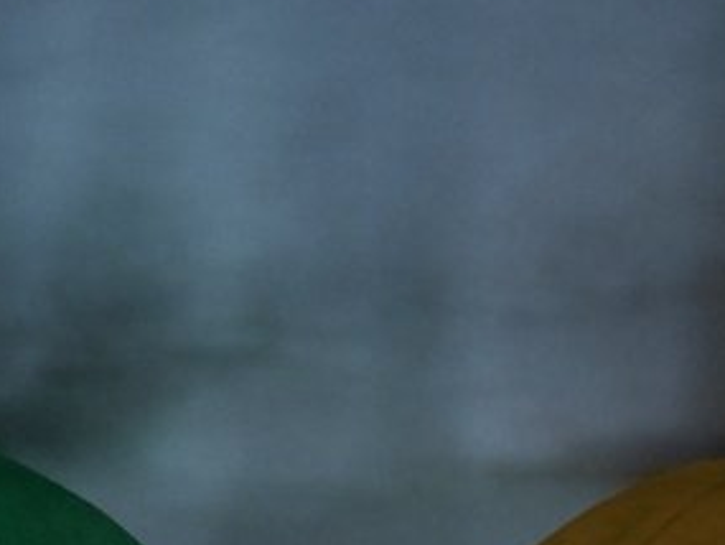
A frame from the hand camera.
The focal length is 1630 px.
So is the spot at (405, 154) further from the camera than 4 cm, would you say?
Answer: Yes.
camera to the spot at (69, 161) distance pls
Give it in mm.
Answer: About 92 mm.
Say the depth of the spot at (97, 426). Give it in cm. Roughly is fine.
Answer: About 15 cm.
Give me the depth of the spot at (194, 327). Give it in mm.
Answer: About 121 mm.
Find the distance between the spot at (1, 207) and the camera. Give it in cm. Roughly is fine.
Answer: About 10 cm.
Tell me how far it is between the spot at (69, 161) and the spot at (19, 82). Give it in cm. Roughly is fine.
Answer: About 1 cm.
